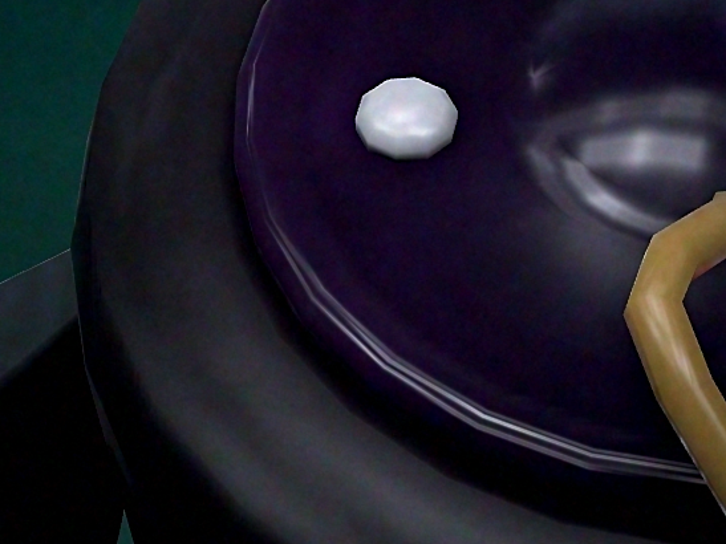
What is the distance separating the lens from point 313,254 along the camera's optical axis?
7.4 cm

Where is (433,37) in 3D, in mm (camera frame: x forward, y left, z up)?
(84, -4, 12)

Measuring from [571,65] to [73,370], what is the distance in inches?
1.29

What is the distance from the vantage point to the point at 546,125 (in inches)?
3.07

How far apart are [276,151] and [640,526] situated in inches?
0.97

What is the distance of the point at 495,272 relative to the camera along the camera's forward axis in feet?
0.245

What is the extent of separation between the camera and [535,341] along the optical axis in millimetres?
72

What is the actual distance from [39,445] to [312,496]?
2.3 cm

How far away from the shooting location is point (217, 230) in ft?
0.258

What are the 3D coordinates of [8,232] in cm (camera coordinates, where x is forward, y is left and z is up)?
(22.0, 4.7, 0.5)

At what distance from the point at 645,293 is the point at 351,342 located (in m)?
0.015

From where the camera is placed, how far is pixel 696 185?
2.94 inches

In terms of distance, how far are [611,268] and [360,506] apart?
16 millimetres

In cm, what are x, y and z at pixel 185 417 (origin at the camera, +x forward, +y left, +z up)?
(7.3, 0.8, -0.6)

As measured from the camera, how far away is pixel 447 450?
7.1cm

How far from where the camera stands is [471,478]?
70 millimetres

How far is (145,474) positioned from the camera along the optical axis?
0.076 m
